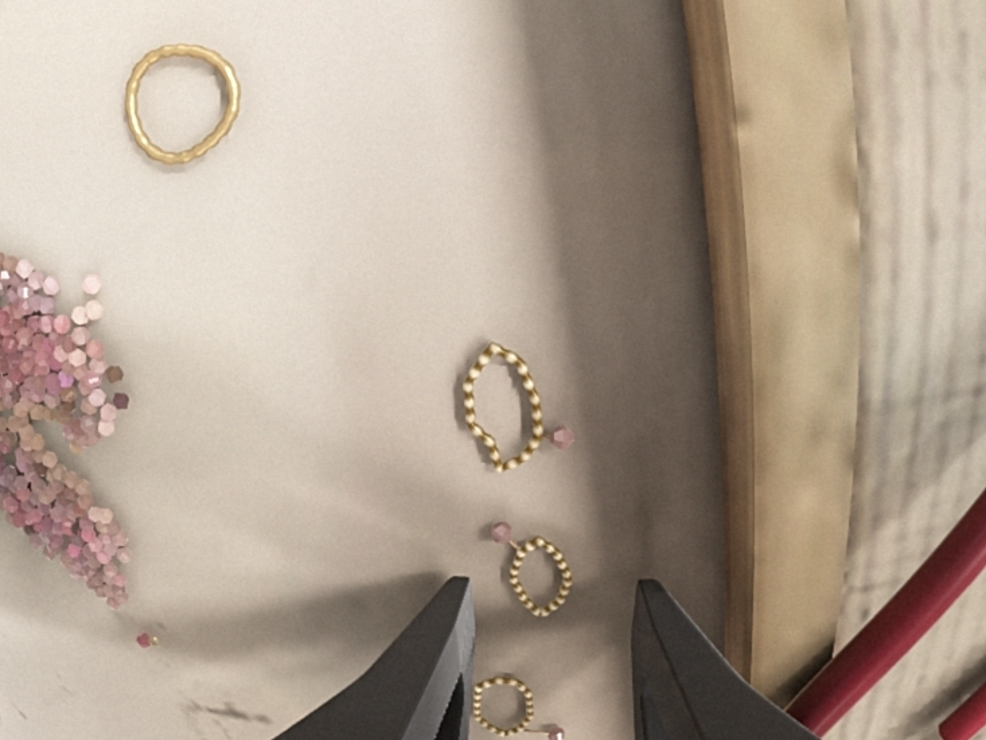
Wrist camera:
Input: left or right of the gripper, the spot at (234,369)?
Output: left
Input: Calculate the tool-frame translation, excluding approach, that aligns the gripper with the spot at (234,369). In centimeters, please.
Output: left: 4.6 centimeters / up: 3.8 centimeters
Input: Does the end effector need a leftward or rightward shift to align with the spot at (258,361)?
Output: left
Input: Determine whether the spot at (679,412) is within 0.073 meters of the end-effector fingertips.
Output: yep
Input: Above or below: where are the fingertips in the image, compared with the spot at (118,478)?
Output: below
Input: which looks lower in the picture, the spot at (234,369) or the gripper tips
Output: the gripper tips
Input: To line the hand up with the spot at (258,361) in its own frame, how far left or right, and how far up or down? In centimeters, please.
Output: left: 4.2 centimeters / up: 3.9 centimeters
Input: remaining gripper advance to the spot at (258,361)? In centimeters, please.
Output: ~0.5 centimeters
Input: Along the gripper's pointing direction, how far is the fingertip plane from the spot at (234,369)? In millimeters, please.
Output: ~5 millimeters
